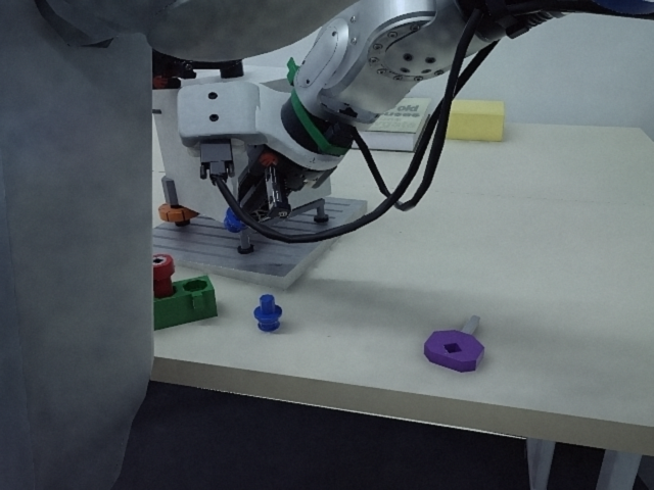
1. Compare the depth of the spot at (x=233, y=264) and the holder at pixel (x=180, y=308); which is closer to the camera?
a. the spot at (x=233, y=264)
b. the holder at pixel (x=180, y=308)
b
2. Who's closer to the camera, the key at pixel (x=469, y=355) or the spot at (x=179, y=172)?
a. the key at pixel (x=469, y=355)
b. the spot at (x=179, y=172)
a
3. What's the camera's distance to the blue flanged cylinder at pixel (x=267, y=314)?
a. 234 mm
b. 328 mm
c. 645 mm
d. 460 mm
d
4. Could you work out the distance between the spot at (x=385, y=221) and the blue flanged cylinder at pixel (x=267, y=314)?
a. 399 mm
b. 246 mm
b
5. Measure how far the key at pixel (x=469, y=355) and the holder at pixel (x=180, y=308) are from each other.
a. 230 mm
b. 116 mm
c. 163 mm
a
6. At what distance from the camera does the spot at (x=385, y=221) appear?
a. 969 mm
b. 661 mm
b
